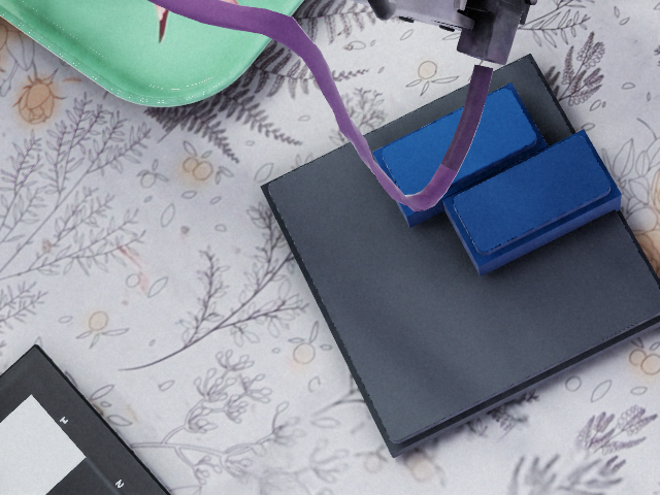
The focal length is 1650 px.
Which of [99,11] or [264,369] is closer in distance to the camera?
[264,369]

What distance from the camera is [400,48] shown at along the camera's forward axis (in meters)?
0.718

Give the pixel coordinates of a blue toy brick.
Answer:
[584,190]

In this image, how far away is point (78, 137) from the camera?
2.383 feet

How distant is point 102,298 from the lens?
2.306 ft

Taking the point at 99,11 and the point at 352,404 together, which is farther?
the point at 99,11

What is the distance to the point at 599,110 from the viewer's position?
69.7cm

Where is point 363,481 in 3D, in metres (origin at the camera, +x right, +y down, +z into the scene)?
(0.014, 0.094, 0.665)

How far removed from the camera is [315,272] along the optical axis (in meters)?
0.678

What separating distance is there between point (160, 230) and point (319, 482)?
0.426 ft

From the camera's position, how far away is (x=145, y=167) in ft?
2.355

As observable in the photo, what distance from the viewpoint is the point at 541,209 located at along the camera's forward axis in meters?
0.653

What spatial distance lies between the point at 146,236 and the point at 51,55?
0.099m

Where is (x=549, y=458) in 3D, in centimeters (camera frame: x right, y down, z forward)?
(8.7, 8.4, 65.8)

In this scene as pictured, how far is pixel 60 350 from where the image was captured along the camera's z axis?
0.699 metres

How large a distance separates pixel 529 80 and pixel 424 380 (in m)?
0.135

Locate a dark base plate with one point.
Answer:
(394, 295)

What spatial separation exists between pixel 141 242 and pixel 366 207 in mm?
100
